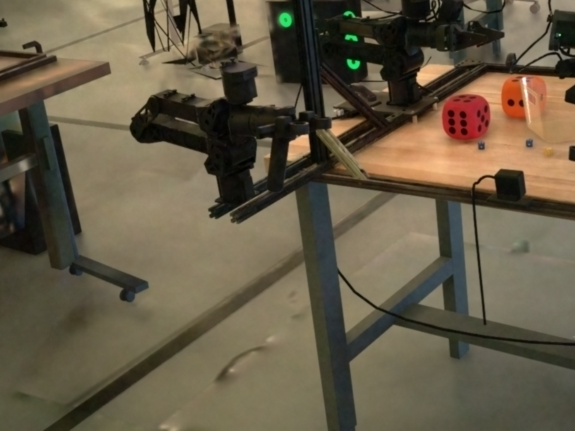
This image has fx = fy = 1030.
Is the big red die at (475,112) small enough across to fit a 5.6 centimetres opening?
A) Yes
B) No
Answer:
B)
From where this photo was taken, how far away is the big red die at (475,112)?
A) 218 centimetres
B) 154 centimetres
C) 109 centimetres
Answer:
A)
